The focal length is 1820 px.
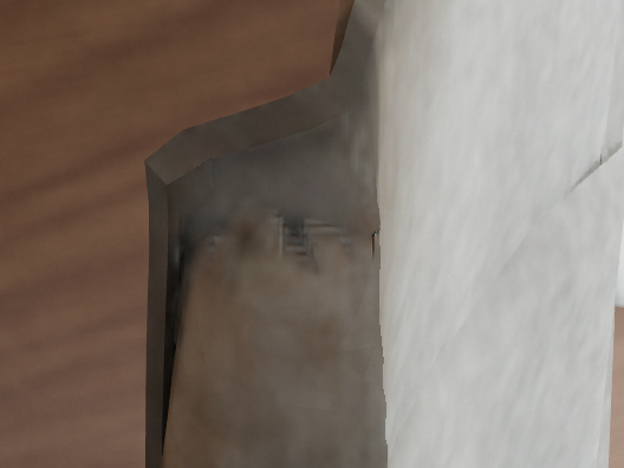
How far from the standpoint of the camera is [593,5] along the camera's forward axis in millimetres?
173

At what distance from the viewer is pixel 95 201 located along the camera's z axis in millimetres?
289

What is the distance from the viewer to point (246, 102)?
0.283 metres

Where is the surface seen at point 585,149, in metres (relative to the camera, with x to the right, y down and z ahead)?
(0.027, -0.008, 0.182)

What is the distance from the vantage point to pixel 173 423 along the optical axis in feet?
0.281

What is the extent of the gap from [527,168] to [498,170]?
0.40 inches

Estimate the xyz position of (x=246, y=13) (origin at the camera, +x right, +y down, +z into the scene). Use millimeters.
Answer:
(-10, -34, 277)

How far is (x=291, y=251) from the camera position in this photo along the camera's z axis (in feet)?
0.292

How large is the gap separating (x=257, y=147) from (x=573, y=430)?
105mm

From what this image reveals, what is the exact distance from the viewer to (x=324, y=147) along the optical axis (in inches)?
3.61

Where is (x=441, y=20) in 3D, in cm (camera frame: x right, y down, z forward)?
(0.9, -1.5, 12.7)

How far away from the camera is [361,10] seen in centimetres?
10.4

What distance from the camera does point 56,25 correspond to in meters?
0.278

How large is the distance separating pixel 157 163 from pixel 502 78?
0.064m

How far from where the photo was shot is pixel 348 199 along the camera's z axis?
0.091 metres
